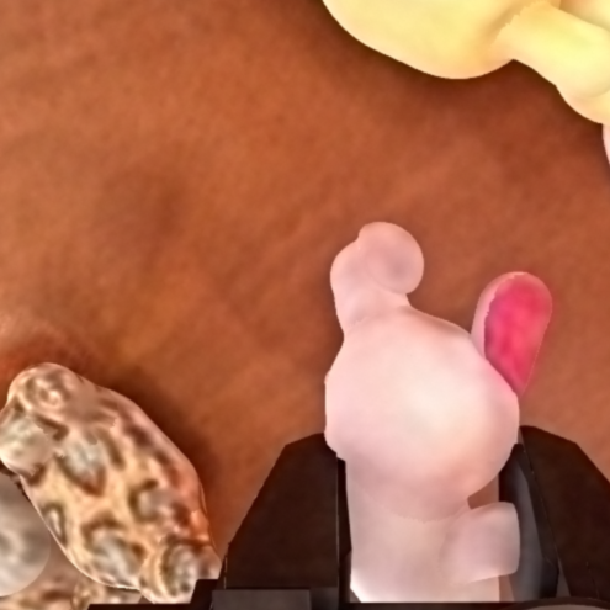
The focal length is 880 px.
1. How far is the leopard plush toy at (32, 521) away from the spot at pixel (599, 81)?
~13.6 centimeters.
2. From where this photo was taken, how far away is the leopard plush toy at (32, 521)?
~18.2 centimeters.
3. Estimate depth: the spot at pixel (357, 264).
~14.9 centimeters.
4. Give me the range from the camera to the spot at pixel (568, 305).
~18.2 centimeters.
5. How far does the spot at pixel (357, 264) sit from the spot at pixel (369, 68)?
~4.4 centimeters.
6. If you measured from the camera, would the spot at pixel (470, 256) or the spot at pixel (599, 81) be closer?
The spot at pixel (599, 81).
